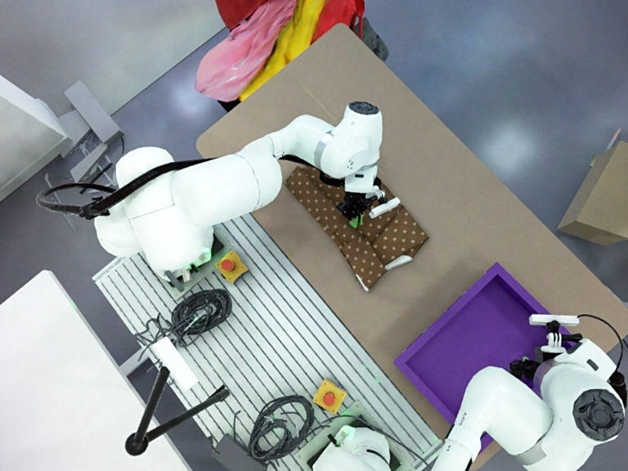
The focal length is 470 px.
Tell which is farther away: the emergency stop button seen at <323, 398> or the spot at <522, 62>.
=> the spot at <522, 62>
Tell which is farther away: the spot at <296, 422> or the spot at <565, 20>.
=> the spot at <565, 20>
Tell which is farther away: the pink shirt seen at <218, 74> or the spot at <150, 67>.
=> the spot at <150, 67>
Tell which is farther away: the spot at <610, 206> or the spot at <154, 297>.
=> the spot at <610, 206>
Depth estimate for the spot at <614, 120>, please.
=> 7.2 feet
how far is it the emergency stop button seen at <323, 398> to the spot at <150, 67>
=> 6.5 feet
